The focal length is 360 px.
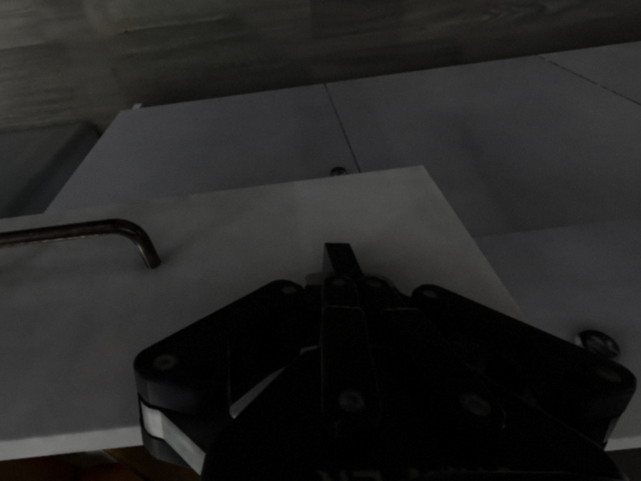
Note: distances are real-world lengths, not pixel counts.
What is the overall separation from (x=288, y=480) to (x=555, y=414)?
2.75 inches

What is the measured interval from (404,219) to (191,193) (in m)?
0.352

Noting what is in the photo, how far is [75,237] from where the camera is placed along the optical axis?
17.0 cm

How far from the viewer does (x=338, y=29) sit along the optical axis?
77.6 cm

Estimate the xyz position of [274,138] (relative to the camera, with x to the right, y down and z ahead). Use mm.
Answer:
(-78, -169, 583)

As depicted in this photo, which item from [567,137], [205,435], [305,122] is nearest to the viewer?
[205,435]

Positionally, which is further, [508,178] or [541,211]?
[508,178]

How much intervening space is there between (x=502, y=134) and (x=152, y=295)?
1.754 feet

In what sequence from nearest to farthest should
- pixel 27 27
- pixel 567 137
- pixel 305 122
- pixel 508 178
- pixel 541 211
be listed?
pixel 541 211, pixel 508 178, pixel 567 137, pixel 305 122, pixel 27 27

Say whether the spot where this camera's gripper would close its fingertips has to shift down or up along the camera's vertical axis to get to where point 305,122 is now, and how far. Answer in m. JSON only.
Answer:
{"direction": "up", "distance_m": 0.216}

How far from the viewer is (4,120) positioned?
31.10 inches

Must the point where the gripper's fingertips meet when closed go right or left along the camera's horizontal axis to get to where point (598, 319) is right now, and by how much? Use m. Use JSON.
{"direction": "right", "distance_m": 0.170}

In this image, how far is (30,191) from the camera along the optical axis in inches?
23.41

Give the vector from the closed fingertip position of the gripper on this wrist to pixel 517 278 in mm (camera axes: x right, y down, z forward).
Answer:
(136, 17, 99)

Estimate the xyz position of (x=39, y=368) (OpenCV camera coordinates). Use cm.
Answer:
(-12.5, 5.7, 14.8)

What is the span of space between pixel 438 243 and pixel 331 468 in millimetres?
148

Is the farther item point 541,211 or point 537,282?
point 541,211

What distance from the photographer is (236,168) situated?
51.8cm

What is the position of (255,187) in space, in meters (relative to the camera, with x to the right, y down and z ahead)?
(-0.046, -0.037, 0.245)

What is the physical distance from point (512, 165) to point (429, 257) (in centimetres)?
36.2

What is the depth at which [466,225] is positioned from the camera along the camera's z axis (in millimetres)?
398

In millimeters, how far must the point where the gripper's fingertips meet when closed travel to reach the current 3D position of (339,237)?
31

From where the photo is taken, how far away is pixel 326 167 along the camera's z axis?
1.654 feet

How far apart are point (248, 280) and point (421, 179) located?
13.2cm

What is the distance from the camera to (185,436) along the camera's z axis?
75 millimetres

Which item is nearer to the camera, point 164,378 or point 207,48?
point 164,378

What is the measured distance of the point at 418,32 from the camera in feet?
2.638
